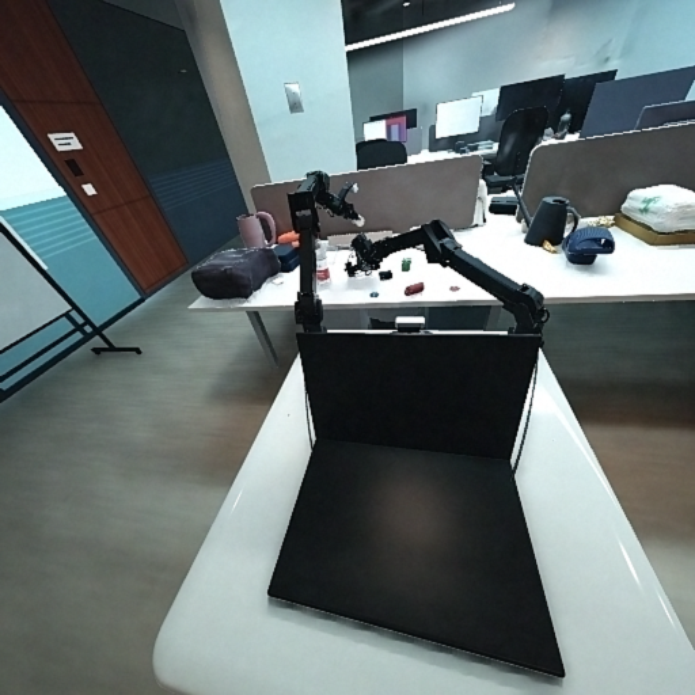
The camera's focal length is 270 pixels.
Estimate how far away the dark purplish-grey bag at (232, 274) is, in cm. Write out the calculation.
True size ≈ 38.2 cm
Endpoints: (191, 279), (279, 270)
Apparent size = √((279 − 191)² + (279 − 270)²) = 88 px
Depth = focal length × true size ÷ apparent size = 270 × 38.2 ÷ 88 = 117.2 cm
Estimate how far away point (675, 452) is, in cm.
114.6
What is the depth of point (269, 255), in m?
1.242
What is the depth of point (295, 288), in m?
1.201
